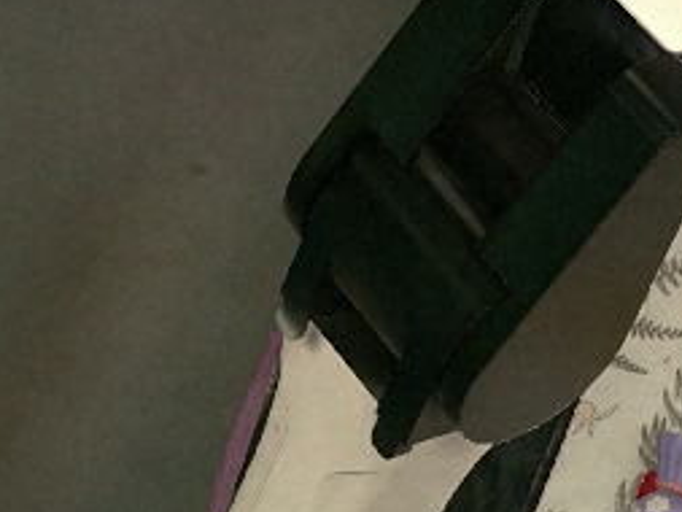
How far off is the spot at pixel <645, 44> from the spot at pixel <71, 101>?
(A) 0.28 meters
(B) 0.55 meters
(B) 0.55 meters
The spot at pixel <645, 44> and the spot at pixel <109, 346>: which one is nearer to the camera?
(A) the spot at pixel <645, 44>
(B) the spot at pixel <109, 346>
(A) the spot at pixel <645, 44>
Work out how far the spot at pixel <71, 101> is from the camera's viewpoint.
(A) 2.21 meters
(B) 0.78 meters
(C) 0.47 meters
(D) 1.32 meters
(D) 1.32 meters
